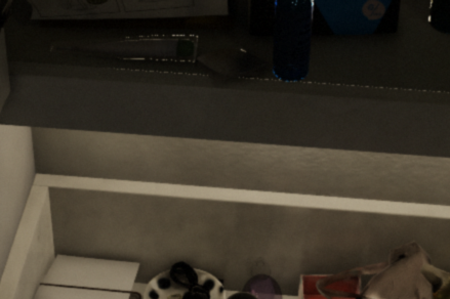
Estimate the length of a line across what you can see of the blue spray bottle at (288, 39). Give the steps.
Physical size ≈ 3.1 cm
Edges: (273, 39), (310, 41)
Apparent size = √((310 − 273)² + (41 − 39)²) = 37 px
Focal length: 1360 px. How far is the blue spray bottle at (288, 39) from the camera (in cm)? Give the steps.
Distance = focal length × physical size / apparent size = 1360 × 3.1 / 37 = 113.9 cm
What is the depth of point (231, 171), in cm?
162.7
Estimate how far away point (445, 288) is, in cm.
160.8
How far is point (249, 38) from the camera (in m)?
1.220
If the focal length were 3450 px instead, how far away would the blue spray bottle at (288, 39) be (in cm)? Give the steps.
Distance = focal length × physical size / apparent size = 3450 × 3.1 / 37 = 289.1 cm
